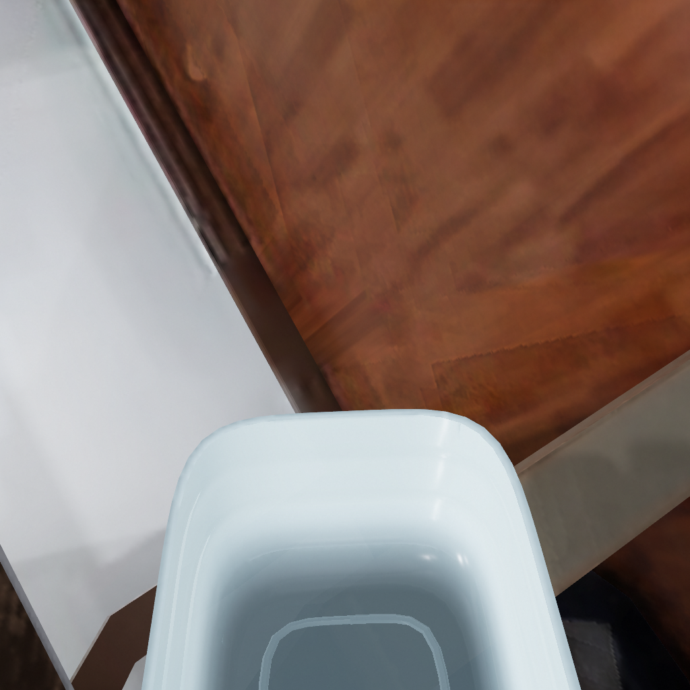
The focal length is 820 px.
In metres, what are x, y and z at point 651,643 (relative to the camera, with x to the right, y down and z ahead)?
(0.413, 0.402, 1.108)

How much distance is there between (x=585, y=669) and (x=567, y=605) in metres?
0.11

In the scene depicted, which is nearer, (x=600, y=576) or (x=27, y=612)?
(x=27, y=612)

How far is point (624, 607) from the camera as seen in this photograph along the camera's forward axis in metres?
1.12

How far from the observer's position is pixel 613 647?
1153mm

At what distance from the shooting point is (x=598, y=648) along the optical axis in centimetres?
118.8

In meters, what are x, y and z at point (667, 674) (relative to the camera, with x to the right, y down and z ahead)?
(0.431, 0.440, 1.098)

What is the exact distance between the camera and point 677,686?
43.13 inches

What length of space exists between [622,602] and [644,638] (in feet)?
0.17

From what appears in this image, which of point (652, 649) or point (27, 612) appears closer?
point (27, 612)

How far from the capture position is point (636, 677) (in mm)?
1134

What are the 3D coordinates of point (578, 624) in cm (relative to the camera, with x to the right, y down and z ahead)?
(34.0, 40.8, 119.8)

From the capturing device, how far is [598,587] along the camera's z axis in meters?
1.15

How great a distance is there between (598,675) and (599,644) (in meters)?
0.06

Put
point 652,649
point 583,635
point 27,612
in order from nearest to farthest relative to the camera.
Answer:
point 27,612
point 652,649
point 583,635

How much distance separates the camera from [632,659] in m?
1.13

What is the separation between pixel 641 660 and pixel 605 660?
78mm

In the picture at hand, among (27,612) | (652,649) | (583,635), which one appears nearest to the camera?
(27,612)

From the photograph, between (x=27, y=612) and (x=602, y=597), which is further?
(x=602, y=597)

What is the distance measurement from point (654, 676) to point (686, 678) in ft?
0.13

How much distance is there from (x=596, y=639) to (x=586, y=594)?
77 millimetres

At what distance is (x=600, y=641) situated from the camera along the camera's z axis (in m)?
1.18

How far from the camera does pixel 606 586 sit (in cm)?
114.2
